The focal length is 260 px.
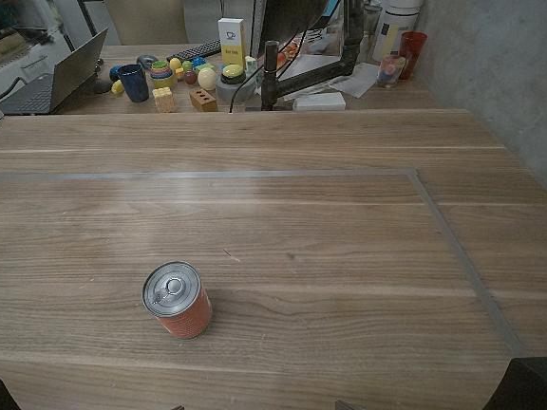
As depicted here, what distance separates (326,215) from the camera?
0.49m

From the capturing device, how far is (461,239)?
18.65 inches

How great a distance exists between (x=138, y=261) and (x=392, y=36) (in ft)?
3.78

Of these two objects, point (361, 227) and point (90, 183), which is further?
point (90, 183)

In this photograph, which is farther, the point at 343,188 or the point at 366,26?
the point at 366,26

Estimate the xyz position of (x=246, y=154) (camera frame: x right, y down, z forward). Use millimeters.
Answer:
(-69, -121, 605)

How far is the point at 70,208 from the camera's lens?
1.568ft

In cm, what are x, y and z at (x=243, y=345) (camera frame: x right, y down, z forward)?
(-4.3, 18.8, 34.3)

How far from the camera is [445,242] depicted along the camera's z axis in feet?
1.54

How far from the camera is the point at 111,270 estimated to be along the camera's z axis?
1.310ft

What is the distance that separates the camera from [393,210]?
51.0 cm

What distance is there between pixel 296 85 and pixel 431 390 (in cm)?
71.9

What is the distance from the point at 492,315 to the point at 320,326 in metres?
0.24

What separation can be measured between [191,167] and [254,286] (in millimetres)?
315

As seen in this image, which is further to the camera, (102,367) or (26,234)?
(26,234)

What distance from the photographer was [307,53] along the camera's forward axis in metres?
1.14

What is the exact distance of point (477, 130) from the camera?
2.261ft
